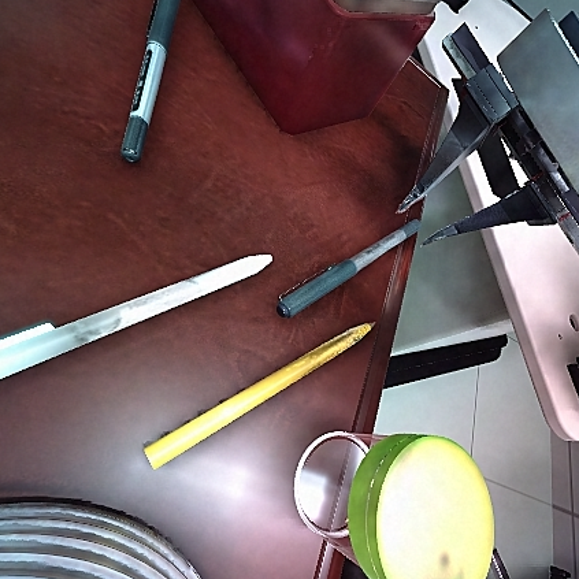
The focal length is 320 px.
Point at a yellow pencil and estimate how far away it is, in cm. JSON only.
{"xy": [292, 370], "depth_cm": 16.3}
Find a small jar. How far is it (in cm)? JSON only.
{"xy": [393, 501], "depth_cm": 9.5}
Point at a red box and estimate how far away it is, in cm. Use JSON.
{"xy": [316, 80], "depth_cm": 18.6}
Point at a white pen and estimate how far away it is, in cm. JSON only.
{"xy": [17, 349], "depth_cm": 11.7}
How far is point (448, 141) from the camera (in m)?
0.209
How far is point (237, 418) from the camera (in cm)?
15.3
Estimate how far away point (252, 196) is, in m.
0.194
